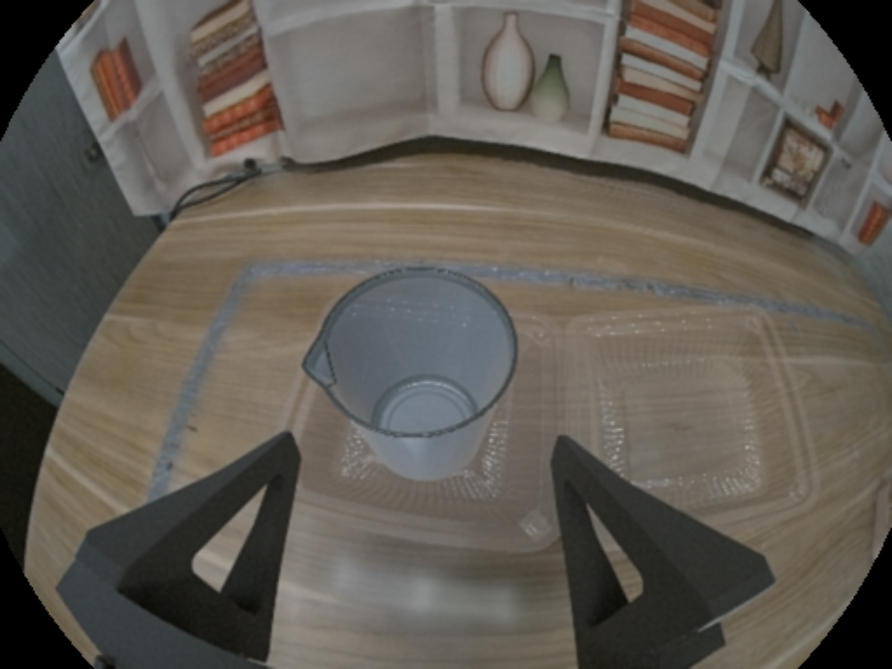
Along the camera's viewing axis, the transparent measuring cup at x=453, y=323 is 16 centimetres out.
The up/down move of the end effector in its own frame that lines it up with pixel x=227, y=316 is 2 centimetres down.
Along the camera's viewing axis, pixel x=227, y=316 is 25 centimetres out.
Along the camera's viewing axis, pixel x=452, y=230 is 31 centimetres out.
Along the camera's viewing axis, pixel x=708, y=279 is 28 centimetres out.
